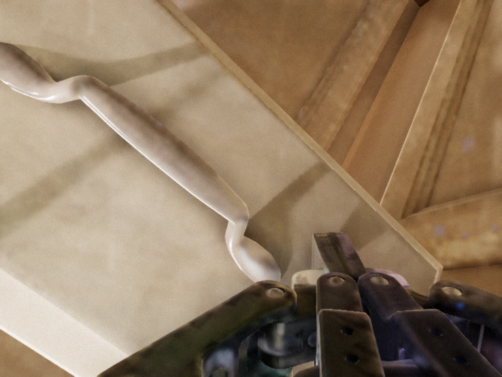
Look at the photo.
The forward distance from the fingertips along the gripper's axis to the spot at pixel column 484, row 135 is 17.4 cm.
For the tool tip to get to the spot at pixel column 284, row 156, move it 1.7 cm left, 3.6 cm up and 2.2 cm forward.
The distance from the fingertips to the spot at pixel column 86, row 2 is 13.1 cm.
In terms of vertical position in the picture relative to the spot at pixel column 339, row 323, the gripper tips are further up.
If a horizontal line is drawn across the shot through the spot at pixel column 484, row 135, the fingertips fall below it.
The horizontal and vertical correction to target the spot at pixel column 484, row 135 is 15.2 cm right and 2.1 cm up.
